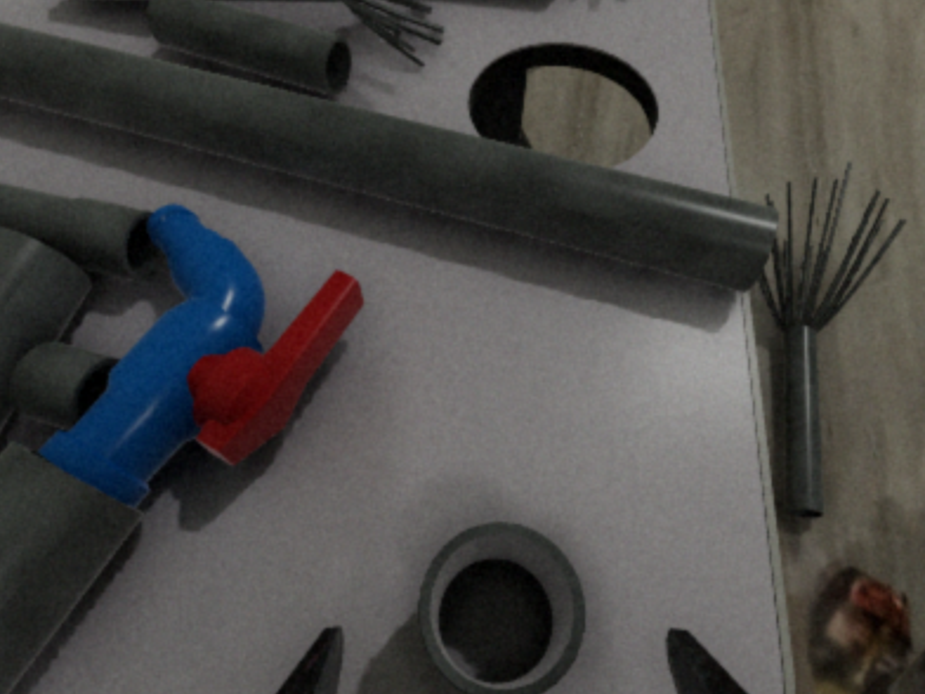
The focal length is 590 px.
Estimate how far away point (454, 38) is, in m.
0.249
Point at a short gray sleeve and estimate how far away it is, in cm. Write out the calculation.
Position in the image: (569, 588)
Endpoints: (417, 612), (585, 612)
Size in pixels = 585 - 417 = 168 px
Physical size ≈ 3.3 cm
Depth = focal length * physical size / size in pixels = 590 * 3.3 / 168 = 11.6 cm
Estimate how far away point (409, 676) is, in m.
0.141
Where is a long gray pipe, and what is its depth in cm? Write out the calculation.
Position in the image: (510, 187)
Endpoints: (272, 169), (290, 92)
Size in pixels = sqrt((290 - 272)^2 + (169 - 92)^2) = 79 px
Physical size ≈ 2.6 cm
Depth = focal length * physical size / size in pixels = 590 * 2.6 / 79 = 19.4 cm
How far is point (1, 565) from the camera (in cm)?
12.2
